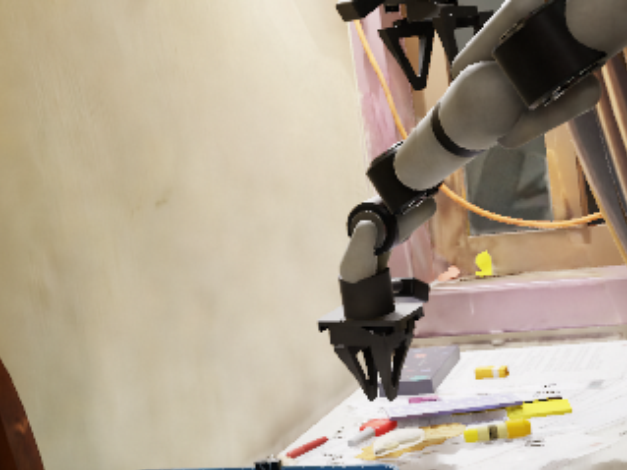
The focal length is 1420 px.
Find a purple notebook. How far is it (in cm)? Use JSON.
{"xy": [396, 413], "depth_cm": 167.0}
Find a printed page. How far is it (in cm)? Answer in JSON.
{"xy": [543, 360], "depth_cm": 189.2}
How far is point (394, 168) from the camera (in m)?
1.442
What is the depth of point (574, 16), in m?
1.178
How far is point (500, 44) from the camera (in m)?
1.204
